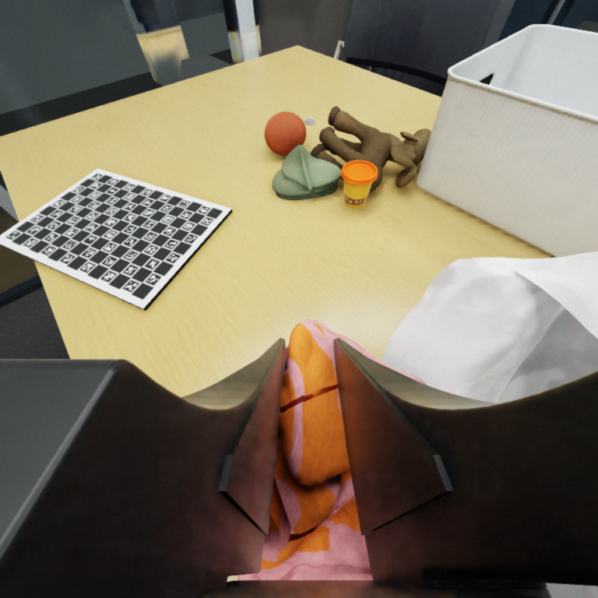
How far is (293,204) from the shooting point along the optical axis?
0.462 meters

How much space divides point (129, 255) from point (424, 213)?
0.466m

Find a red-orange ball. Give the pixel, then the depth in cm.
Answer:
[287,128], 49.2 cm

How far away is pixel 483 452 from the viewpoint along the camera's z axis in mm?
30

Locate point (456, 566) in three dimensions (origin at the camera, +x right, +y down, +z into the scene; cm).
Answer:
(2.1, 3.6, 3.6)

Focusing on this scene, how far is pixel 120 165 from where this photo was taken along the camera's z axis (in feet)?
1.776

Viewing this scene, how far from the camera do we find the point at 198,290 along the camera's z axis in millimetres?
369

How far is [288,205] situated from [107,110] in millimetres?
603

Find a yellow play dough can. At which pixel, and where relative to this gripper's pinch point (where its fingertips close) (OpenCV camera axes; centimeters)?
(360, 196), offset (9.4, -18.5, 29.6)

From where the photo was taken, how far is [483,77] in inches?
16.51

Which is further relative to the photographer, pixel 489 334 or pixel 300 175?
pixel 300 175

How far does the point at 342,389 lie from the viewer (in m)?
0.108

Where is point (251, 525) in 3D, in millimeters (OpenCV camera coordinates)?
(-11, 52, 62)

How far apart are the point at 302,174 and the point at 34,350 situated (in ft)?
5.814

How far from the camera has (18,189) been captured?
506 mm

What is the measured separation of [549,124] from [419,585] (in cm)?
43.8

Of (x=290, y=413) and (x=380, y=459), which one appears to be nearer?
(x=380, y=459)

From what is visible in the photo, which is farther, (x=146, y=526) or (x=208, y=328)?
(x=208, y=328)

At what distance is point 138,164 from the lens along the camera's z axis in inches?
21.30
